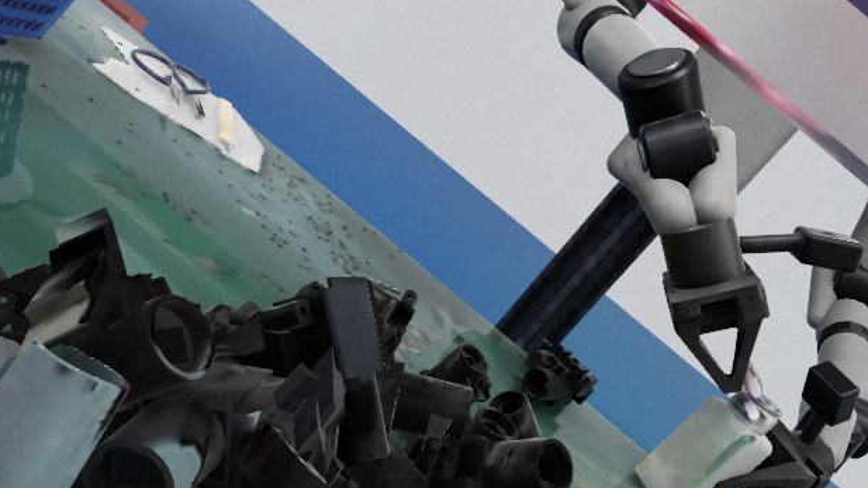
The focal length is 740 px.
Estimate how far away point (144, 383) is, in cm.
21.0
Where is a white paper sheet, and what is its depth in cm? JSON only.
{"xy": [249, 144], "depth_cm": 69.2}
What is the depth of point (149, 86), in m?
0.644
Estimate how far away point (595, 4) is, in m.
0.735
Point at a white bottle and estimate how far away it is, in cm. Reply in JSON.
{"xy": [684, 452], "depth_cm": 64.3}
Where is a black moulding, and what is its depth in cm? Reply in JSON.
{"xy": [494, 480], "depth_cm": 32.7}
